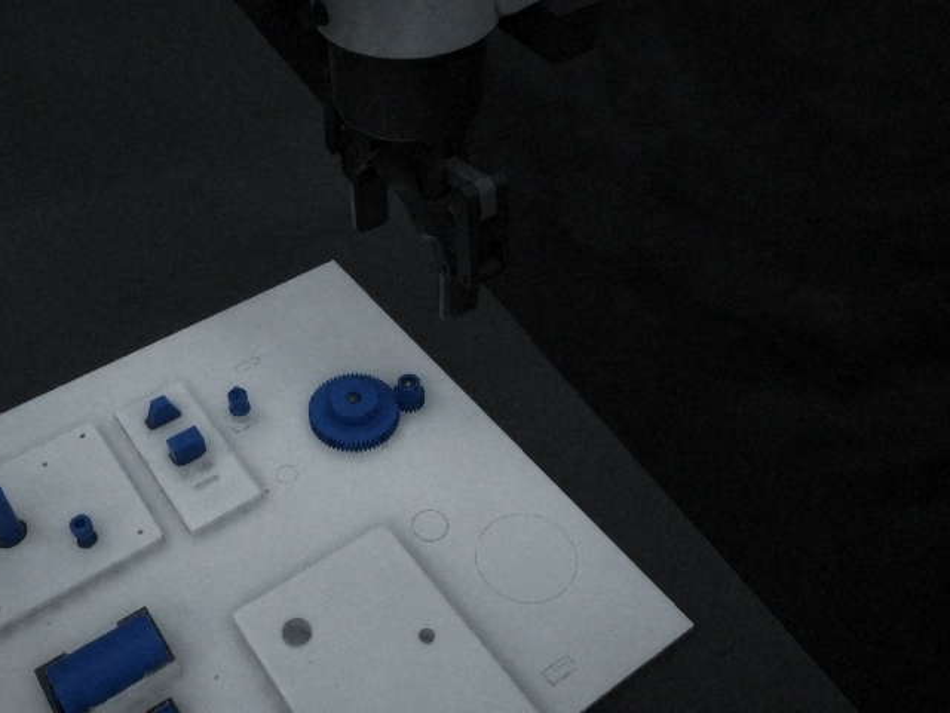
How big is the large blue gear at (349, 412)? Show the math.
Real size ≈ 6.1 cm
Opposite edges: (308, 412), (399, 412)
Size in the image = 399 − 308 = 91 px
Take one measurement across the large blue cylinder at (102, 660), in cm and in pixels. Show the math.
Real size ≈ 3.1 cm
Opposite edges: (91, 641), (120, 692)
Size in the image = √((120 − 91)² + (692 − 641)²) = 59 px
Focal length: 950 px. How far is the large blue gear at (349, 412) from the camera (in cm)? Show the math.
Distance from the camera = focal length × real size ÷ size in the image = 950 × 6.1 ÷ 91 = 63.7 cm
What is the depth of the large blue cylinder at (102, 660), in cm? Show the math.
Distance from the camera = focal length × real size ÷ size in the image = 950 × 3.1 ÷ 59 = 49.9 cm
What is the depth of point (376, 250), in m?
0.78
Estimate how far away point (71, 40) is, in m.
1.01
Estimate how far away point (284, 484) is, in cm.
61.5
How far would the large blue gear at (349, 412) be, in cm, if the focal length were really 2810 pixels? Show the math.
Distance from the camera = focal length × real size ÷ size in the image = 2810 × 6.1 ÷ 91 = 188.4 cm
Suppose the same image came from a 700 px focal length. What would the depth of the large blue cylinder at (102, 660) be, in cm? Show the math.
Distance from the camera = focal length × real size ÷ size in the image = 700 × 3.1 ÷ 59 = 36.8 cm
